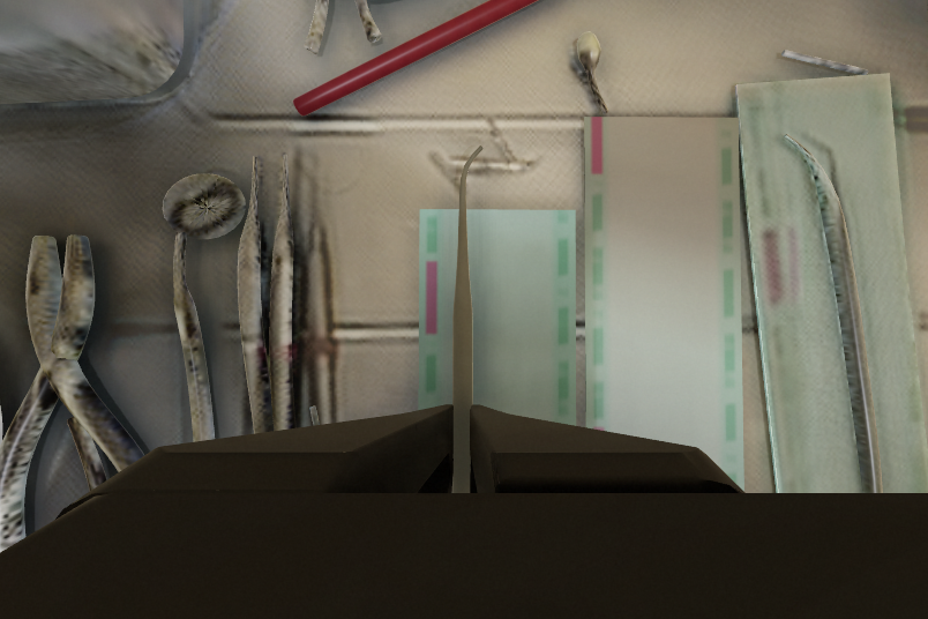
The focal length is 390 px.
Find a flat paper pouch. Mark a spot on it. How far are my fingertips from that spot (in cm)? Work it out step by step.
Where the fingertips would meet: pixel (462, 430), depth ~ 10.4 cm
Flat paper pouch: pixel (674, 359), depth ~ 12.2 cm
Forward = object depth - fingertip depth = 12.2 - 10.4 = 1.8 cm
Right of the fingertips ~ 6.6 cm
Down from the fingertips ~ -1.5 cm
Distance = sqrt(forward**2 + right**2 + down**2) = sqrt(1.8**2 + 6.6**2 + (-1.5)**2) = 7.0 cm
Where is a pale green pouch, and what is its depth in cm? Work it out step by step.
Position in the image: (793, 210)
Opposite edges: (754, 296), (908, 280)
Apparent size = sqrt((908 - 754)**2 + (296 - 280)**2) = 155 px
Physical size ~ 5.0 cm
Depth = focal length * physical size / apparent size = 390 * 5.0 / 155 = 12.6 cm
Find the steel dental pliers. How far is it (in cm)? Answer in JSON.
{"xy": [53, 345], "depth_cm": 11.5}
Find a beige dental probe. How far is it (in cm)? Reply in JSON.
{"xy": [461, 468], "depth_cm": 9.9}
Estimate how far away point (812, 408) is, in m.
0.121
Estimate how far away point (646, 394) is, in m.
0.122
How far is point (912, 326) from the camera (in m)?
0.124
